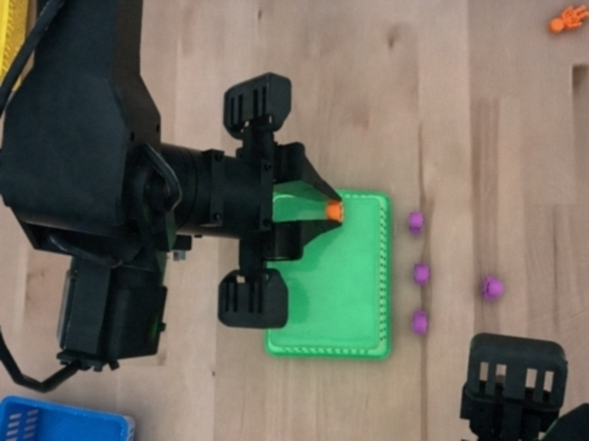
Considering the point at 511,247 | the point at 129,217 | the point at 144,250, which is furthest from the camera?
the point at 511,247

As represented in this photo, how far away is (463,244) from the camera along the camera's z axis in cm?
58.5

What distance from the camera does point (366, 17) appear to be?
0.620m

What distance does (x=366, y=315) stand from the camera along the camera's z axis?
527 millimetres

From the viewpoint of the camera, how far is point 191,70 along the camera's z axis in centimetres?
63.0

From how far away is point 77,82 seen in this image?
0.962 feet

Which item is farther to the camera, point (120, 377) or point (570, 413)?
point (120, 377)

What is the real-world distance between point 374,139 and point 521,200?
0.478ft

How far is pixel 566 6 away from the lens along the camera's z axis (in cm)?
60.3

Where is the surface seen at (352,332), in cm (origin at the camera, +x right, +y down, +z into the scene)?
(4.8, 9.3, 52.6)

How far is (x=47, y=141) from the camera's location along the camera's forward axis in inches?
11.71

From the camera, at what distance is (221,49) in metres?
0.630

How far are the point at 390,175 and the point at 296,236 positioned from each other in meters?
0.181

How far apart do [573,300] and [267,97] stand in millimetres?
334

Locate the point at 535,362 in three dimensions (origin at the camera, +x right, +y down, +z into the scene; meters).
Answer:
(0.139, 0.082, 0.369)

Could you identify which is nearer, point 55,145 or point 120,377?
point 55,145

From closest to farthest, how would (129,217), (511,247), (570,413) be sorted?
(570,413)
(129,217)
(511,247)

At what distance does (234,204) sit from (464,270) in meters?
0.263

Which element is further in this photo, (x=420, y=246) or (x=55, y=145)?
(x=420, y=246)

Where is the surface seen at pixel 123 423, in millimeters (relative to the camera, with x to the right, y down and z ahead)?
(-143, 170, 534)

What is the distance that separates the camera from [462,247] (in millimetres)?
585

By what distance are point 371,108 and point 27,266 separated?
36.6 centimetres

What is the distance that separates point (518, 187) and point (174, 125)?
0.332 meters
